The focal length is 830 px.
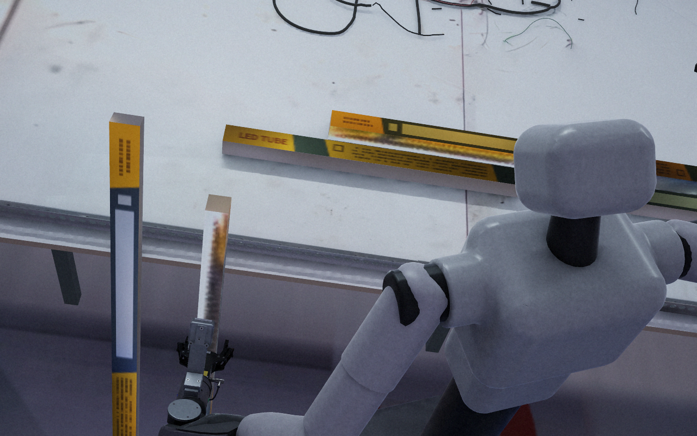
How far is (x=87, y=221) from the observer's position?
161.5 cm

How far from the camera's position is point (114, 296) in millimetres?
1629

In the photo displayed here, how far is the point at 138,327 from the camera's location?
1686 mm

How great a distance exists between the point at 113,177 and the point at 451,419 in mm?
753

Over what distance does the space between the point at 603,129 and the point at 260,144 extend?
2.990ft

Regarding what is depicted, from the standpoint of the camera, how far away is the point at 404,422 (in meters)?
2.06

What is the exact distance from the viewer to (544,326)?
1.10 metres

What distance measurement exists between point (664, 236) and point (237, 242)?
0.82 meters

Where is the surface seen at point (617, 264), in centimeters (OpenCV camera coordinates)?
(37.4, 6.4, 115.1)

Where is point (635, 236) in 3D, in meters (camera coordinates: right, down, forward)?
(0.413, 0.026, 1.193)

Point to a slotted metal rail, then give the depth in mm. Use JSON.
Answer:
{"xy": [379, 262], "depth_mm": 1650}

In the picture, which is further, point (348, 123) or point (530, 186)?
point (348, 123)

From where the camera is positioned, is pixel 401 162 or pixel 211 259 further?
pixel 401 162

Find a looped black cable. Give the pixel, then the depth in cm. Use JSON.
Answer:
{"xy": [349, 24], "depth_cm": 210.6}

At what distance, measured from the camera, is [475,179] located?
71.13 inches

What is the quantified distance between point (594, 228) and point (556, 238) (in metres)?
0.05

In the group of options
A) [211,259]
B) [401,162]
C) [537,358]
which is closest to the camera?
[537,358]

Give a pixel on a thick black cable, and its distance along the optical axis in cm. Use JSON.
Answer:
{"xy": [494, 8], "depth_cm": 223.0}

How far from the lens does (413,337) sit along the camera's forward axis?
112.8cm

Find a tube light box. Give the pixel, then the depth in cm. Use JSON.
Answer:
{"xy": [375, 134], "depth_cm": 184.6}

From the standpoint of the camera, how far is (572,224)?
110.4cm
